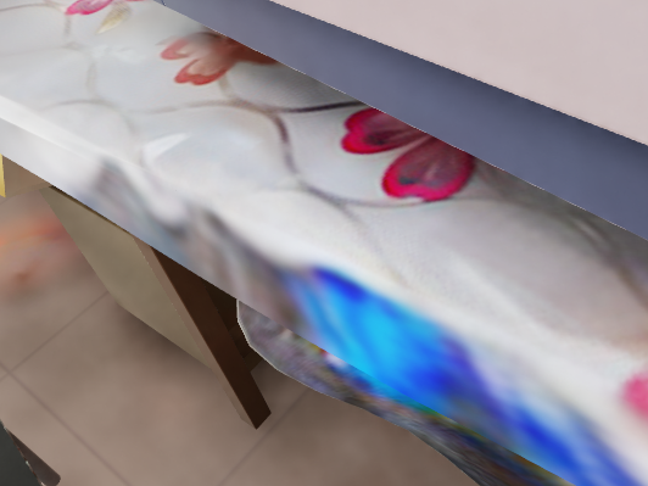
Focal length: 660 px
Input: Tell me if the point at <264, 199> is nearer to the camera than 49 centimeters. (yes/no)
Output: yes
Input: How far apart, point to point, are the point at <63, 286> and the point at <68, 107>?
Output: 111.6 centimeters
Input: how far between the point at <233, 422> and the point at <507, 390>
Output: 90.2 centimeters
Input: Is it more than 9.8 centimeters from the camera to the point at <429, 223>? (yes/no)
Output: yes
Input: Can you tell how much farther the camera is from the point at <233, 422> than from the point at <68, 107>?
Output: 70.7 centimeters
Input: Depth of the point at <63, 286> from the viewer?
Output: 136.3 centimeters
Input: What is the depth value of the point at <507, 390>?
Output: 19.3 centimeters
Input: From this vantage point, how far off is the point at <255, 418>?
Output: 100.6 centimeters
